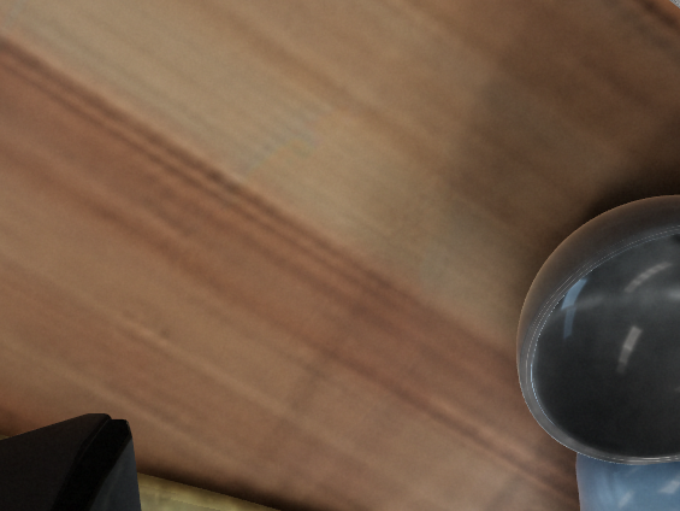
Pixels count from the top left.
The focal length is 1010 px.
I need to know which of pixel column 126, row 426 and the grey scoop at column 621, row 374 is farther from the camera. The grey scoop at column 621, row 374 is more distant.
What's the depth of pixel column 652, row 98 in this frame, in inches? It's roughly 4.8 inches from the lens.
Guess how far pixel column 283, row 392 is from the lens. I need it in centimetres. Roughly 13.9 centimetres.
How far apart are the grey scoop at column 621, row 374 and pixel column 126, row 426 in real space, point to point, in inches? Around 2.9 inches, point to point.
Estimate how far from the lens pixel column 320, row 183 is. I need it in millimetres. Somewhere near 126 millimetres.
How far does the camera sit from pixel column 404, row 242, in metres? It's 0.129 metres away.
